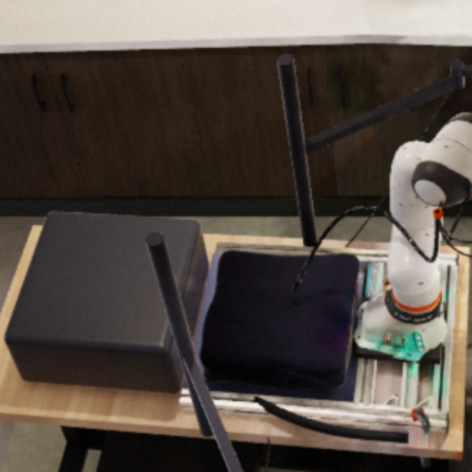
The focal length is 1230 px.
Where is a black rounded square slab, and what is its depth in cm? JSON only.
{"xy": [270, 321], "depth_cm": 294.5}
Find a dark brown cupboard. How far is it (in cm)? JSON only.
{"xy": [124, 146], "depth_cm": 421.6}
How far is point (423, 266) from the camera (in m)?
2.658
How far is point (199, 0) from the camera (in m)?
3.905
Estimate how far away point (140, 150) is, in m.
4.222
